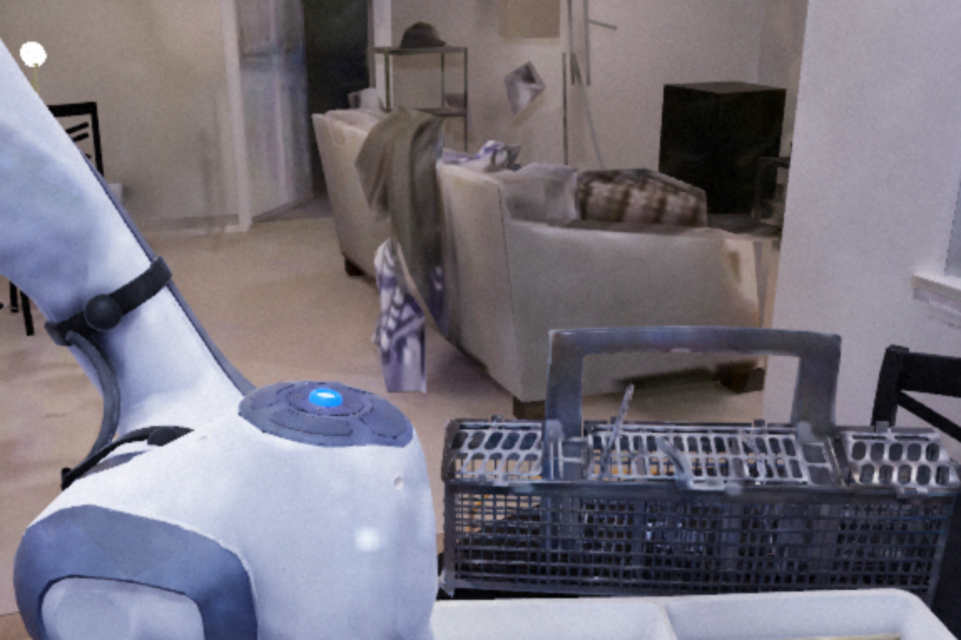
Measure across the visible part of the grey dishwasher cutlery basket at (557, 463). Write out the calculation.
Actual span ≈ 46.7 cm
Opposite edges: (443, 456), (955, 470)
Apparent span = √((955 − 443)² + (470 − 456)²) = 512 px
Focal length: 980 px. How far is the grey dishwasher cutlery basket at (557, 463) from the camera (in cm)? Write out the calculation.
Distance from the camera = focal length × actual span ÷ apparent span = 980 × 46.7 ÷ 512 = 89.4 cm
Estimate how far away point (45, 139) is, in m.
0.42
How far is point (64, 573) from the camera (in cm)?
38.5
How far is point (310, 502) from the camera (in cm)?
37.7
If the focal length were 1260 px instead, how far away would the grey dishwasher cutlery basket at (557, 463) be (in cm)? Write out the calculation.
Distance from the camera = focal length × actual span ÷ apparent span = 1260 × 46.7 ÷ 512 = 114.9 cm
